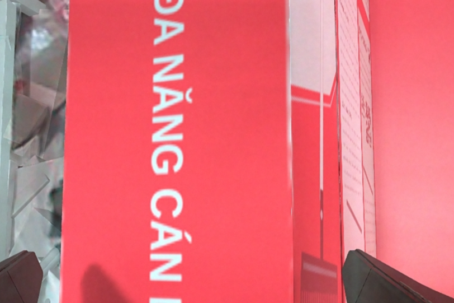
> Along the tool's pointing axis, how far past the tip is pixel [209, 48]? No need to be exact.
Approx. 0.06 m
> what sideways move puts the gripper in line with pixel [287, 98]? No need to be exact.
Right 0.03 m
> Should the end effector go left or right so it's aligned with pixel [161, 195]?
Left
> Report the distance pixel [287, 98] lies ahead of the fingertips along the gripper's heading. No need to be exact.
Approx. 0.04 m
